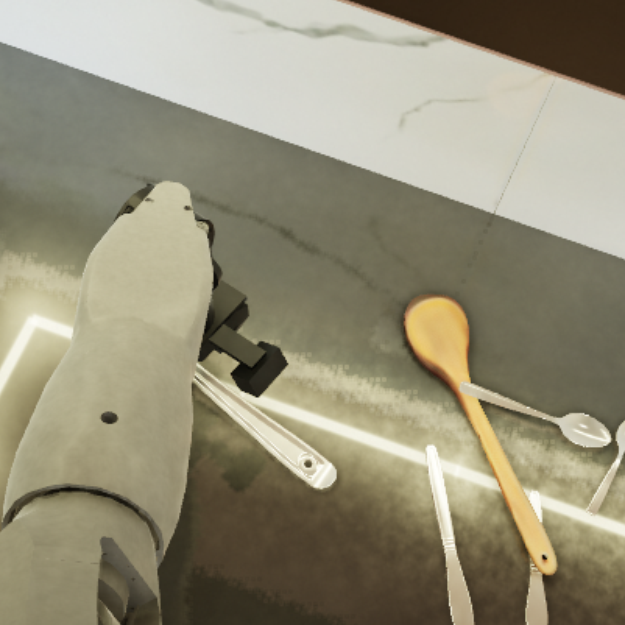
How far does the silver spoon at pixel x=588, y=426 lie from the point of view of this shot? Roughly 1138 mm from the viewpoint.
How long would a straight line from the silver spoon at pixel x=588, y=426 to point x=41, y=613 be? Roughly 712 mm.
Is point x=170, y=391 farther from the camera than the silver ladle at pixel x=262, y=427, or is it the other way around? The silver ladle at pixel x=262, y=427, by depth.
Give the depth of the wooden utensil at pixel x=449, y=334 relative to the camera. 1168 mm or so.
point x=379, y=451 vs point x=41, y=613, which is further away The farther one is point x=379, y=451.
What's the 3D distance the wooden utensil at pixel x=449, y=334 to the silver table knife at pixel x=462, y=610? Estimated: 279 mm.
